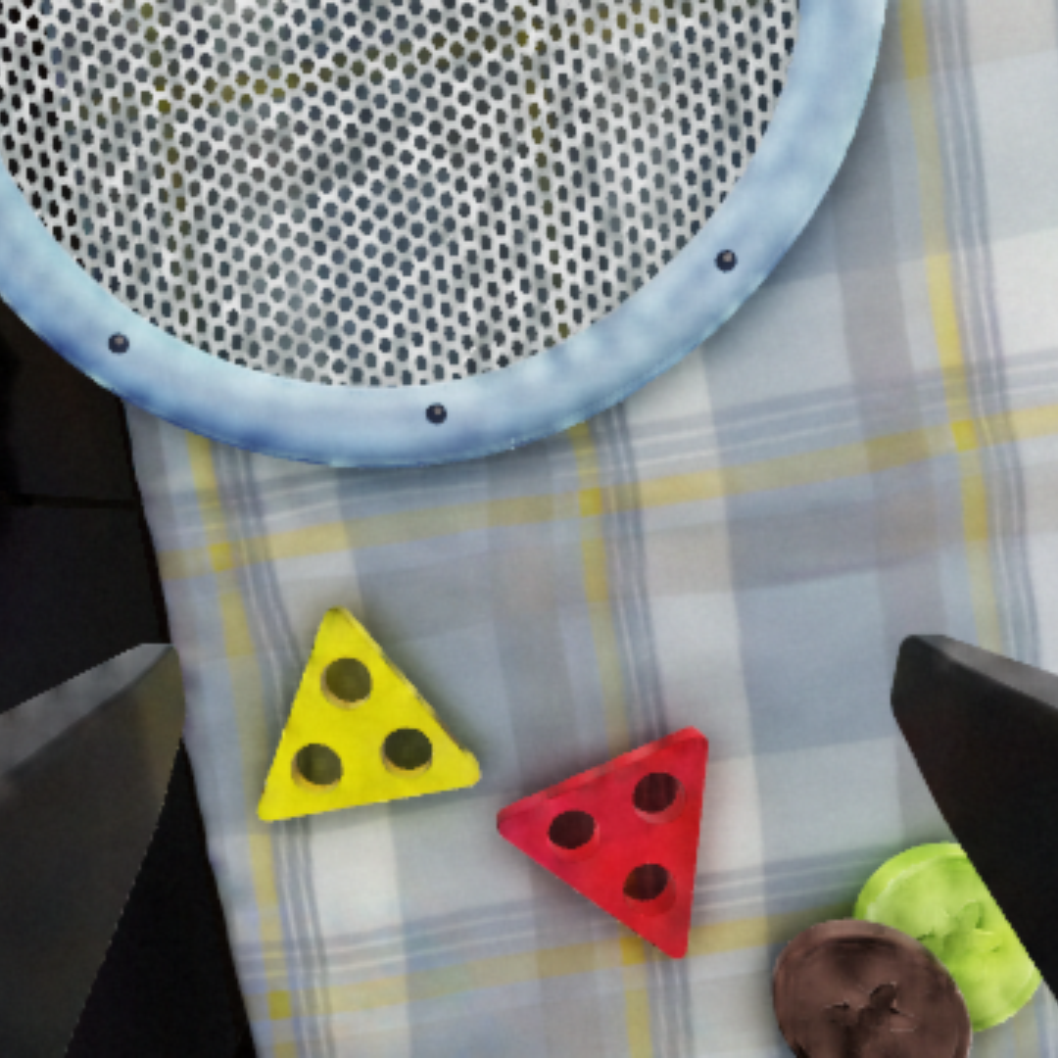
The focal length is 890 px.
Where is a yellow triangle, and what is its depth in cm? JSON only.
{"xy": [360, 736], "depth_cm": 20.7}
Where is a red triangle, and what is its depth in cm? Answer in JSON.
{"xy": [612, 789], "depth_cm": 20.6}
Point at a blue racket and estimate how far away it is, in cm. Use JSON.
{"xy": [818, 145], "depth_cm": 19.3}
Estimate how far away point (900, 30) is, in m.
0.206
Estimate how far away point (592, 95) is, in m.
0.201
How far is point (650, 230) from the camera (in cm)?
20.1
